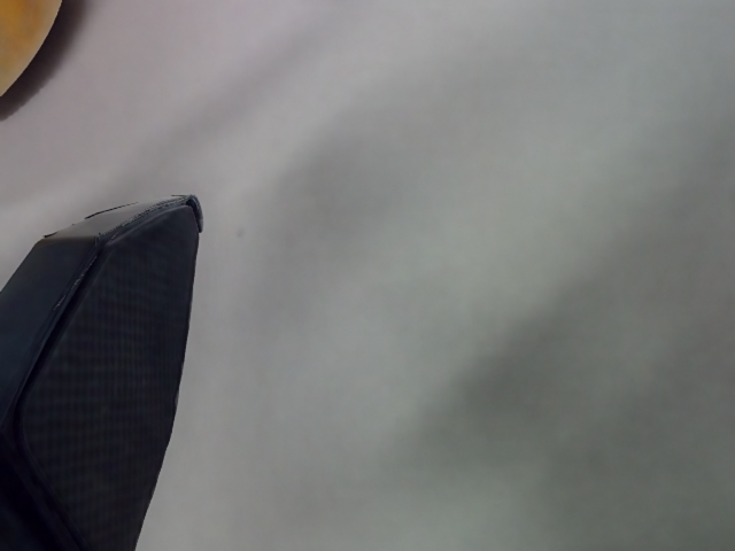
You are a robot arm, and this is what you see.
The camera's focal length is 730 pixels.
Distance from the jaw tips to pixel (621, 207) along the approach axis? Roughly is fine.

2 centimeters.

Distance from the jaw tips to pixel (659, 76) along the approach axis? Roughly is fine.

4 centimeters.

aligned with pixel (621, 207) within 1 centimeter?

No.

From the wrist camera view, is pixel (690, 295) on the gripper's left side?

No.

